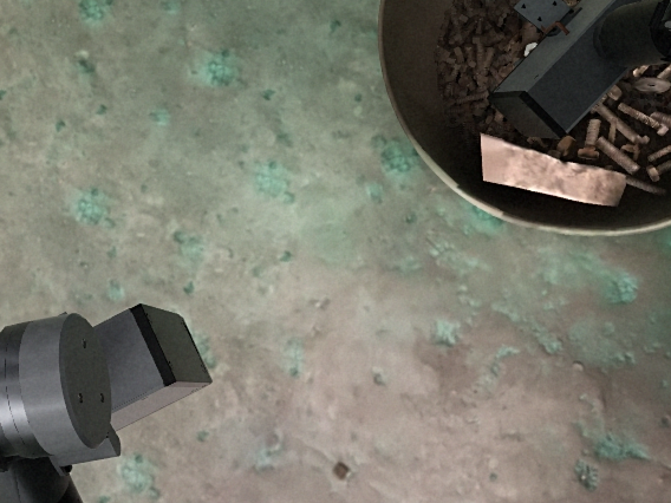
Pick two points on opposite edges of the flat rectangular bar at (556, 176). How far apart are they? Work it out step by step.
Real span ≈ 12.4 cm
Opposite edges: (482, 156), (622, 194)
Span in the image = √((622 − 482)² + (194 − 156)²) = 145 px
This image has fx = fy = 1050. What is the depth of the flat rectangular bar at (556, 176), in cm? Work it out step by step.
Depth = focal length × real span ÷ span in the image = 1050 × 12.4 ÷ 145 = 89.8 cm
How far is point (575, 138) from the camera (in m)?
0.930
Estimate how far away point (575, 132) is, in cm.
93.3
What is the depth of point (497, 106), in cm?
81.4
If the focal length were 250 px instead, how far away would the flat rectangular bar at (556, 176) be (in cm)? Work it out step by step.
Depth = focal length × real span ÷ span in the image = 250 × 12.4 ÷ 145 = 21.4 cm
